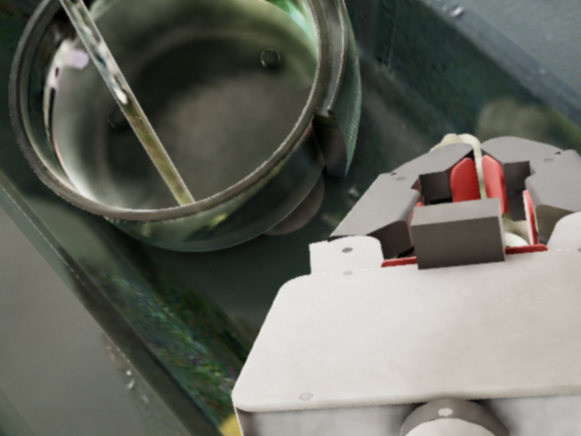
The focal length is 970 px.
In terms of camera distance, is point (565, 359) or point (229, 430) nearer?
point (565, 359)

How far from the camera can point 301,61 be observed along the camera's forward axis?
768 mm

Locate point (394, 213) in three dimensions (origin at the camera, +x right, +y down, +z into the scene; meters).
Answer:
(0.057, -0.003, 0.535)

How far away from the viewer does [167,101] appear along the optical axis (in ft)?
2.565

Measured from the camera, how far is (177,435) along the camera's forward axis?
0.575 m

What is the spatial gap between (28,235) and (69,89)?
6.16 inches

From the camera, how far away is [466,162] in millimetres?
598

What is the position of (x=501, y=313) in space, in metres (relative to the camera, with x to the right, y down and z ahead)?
(0.088, 0.040, 0.406)

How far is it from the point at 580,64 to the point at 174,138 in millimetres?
318

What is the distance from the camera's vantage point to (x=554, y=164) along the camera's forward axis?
0.551 meters

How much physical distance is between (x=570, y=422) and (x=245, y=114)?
18.06 inches

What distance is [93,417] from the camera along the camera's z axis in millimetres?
589

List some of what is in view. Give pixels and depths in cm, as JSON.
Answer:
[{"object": "long thin spout", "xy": [113, 70], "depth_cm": 49.8}]

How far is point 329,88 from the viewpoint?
633mm

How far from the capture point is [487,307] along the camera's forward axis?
41.3 centimetres

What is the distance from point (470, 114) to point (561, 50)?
0.095 meters

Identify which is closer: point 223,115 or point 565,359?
point 565,359

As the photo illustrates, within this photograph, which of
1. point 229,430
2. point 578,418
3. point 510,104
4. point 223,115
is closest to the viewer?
point 578,418
